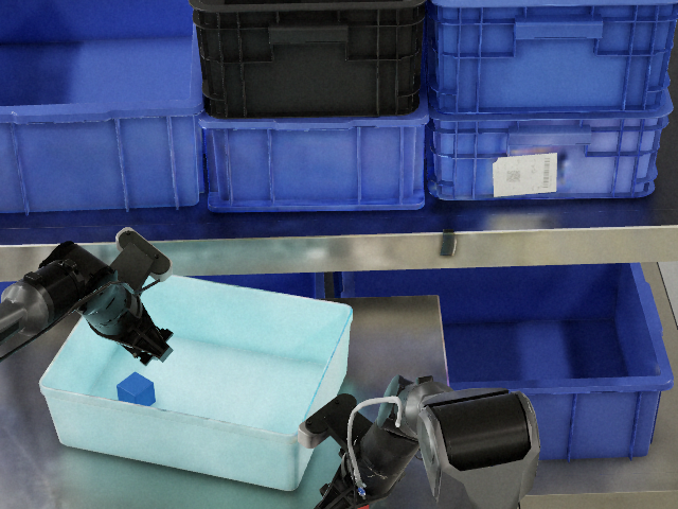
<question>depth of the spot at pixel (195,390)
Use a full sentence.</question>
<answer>The distance from the camera to the spot at pixel (195,390) is 2.00 m.</answer>
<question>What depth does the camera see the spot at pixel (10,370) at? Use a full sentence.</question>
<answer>The depth of the spot at pixel (10,370) is 2.04 m.</answer>
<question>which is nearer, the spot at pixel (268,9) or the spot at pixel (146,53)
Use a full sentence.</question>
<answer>For the spot at pixel (268,9) versus the spot at pixel (146,53), closer to the camera is the spot at pixel (268,9).</answer>
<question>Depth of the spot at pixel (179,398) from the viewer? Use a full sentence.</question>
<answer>From where the picture was taken, the spot at pixel (179,398) is about 1.99 m away.</answer>
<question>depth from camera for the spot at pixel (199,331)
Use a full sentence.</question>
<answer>In this image, the depth of the spot at pixel (199,331) is roughly 2.06 m.</answer>
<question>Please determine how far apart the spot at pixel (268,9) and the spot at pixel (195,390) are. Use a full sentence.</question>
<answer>In the real scene, the spot at pixel (268,9) and the spot at pixel (195,390) are separated by 0.49 m, point to point.</answer>
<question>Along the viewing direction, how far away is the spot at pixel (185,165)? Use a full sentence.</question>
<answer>The distance between the camera and the spot at pixel (185,165) comes out to 2.10 m.</answer>
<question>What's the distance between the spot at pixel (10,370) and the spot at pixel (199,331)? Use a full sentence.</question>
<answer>The Euclidean distance from the spot at pixel (10,370) to the spot at pixel (199,331) measures 0.25 m.</answer>
